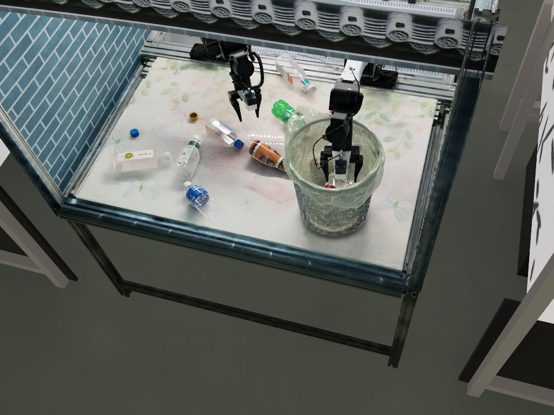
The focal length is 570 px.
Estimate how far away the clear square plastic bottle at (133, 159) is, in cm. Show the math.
True span ≈ 18.7 cm
Opposite edges: (108, 163), (164, 156)
Apparent span = √((164 - 108)² + (163 - 156)²) = 56 px
Depth = focal length · true span / apparent span = 570 · 18.7 / 56 = 190.3 cm
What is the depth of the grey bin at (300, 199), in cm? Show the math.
True span ≈ 20.7 cm
Opposite edges: (299, 208), (366, 217)
Apparent span = √((366 - 299)² + (217 - 208)²) = 68 px
Depth = focal length · true span / apparent span = 570 · 20.7 / 68 = 173.5 cm
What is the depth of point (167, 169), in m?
1.949
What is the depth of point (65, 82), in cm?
186.4
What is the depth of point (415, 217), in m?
1.777
